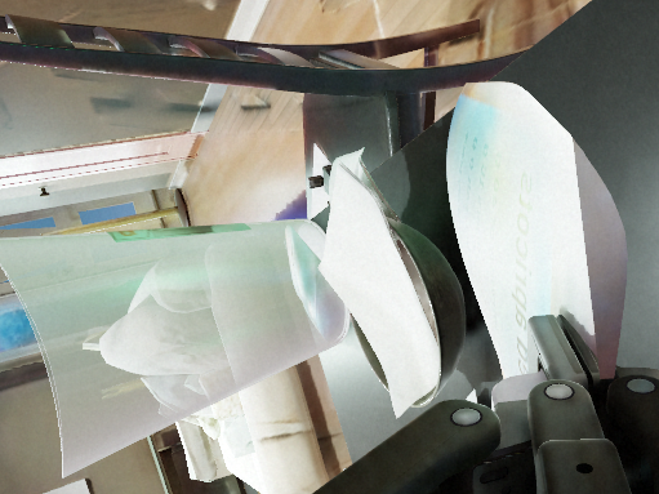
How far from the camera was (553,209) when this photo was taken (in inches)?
6.19

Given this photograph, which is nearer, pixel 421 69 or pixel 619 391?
pixel 619 391

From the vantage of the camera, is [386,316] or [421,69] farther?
[421,69]

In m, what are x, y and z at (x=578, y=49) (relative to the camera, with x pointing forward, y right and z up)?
(0.380, 0.144, 0.114)

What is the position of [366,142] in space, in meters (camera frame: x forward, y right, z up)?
(1.360, 0.082, 0.204)

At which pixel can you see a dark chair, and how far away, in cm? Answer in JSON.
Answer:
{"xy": [355, 81], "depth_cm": 121.4}

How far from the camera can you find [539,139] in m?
0.165

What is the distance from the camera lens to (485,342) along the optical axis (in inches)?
21.36

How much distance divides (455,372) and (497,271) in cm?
40.9

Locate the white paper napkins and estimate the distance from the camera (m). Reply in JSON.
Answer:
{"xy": [350, 270], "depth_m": 0.614}

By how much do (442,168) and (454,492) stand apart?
45.0cm

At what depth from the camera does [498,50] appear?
1.618 m

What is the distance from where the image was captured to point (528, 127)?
0.176m

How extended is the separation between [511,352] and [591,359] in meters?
0.077

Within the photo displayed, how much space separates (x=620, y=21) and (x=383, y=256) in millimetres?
270

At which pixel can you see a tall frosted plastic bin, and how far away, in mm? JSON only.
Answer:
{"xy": [221, 293], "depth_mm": 738}

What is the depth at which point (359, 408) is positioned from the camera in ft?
2.831

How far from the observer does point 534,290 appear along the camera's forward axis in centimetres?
17.7

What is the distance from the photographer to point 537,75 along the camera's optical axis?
1.370 feet

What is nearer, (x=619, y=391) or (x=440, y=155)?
(x=619, y=391)
